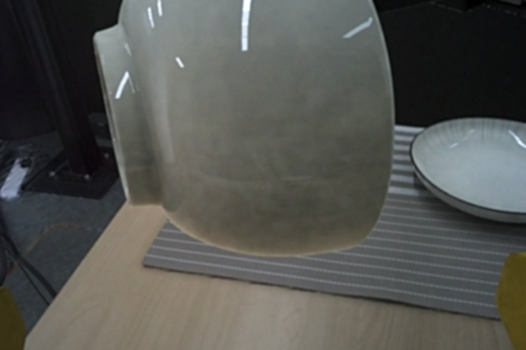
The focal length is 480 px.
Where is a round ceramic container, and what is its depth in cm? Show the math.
Position in the image: (239, 87)
Edges: (104, 101), (393, 101)
Apparent size = 393 − 104 = 289 px
Actual size ≈ 7.5 cm
Distance = focal length × actual size ÷ apparent size = 480 × 7.5 ÷ 289 = 12.5 cm
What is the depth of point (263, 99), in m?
0.114
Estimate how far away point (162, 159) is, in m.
0.131
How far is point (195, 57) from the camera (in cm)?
11.7
